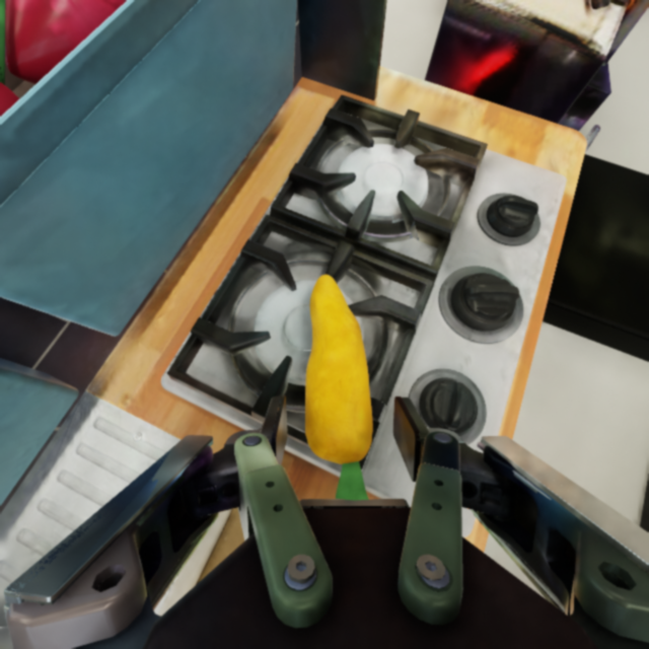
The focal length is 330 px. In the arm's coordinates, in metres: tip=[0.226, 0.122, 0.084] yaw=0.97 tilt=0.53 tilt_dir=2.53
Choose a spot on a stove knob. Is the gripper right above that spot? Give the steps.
Stove knob: at (494, 305)
Where the gripper would land: (337, 417)
Error right in the picture ≈ 0.106 m
Error up in the picture ≈ 0.072 m
Picture right, in the arm's axes = (cos(yaw), sin(yaw)) = (cos(0.97), sin(0.97)) = (0.565, 0.825)
Picture up, in the arm's axes = (-sin(yaw), cos(yaw)) = (-0.825, 0.565)
Move = error right · picture right + error up · picture up = 0.106 · (0.565, 0.825) + 0.072 · (-0.825, 0.565) = (0.000, 0.128) m
Goal = tip + move = (0.226, 0.122) + (0.000, 0.128) = (0.226, 0.250) m
Length of the move = √(0.000² + 0.128²) = 0.128 m
Lined up (within 0.02 m)? 0.128 ≥ 0.02, so no
